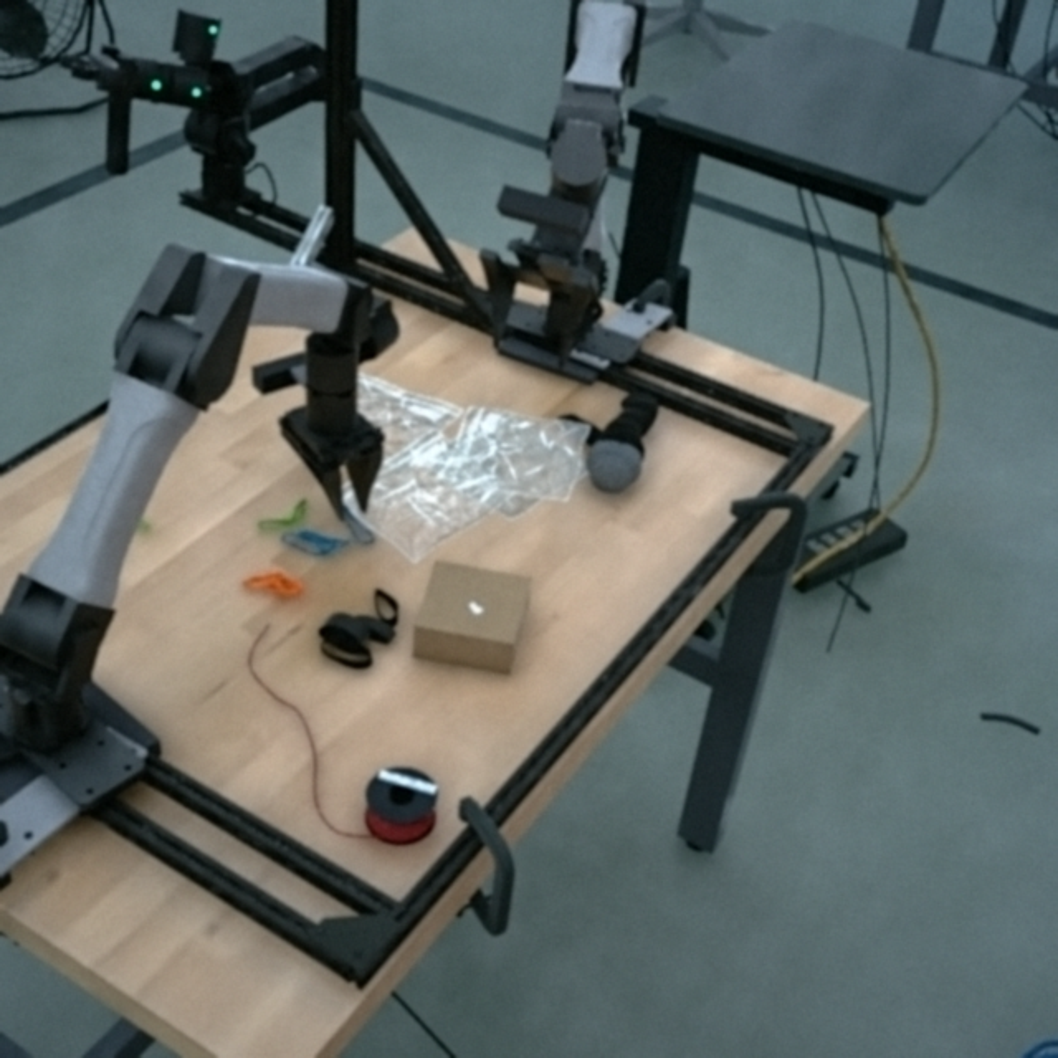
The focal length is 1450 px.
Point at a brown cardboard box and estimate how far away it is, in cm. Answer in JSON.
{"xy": [468, 633], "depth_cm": 145.7}
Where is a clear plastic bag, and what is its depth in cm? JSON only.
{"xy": [404, 501], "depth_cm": 165.4}
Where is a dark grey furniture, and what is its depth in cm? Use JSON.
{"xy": [809, 101], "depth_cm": 238.3}
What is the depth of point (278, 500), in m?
1.670
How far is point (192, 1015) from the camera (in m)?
1.154
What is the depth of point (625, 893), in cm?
237.6
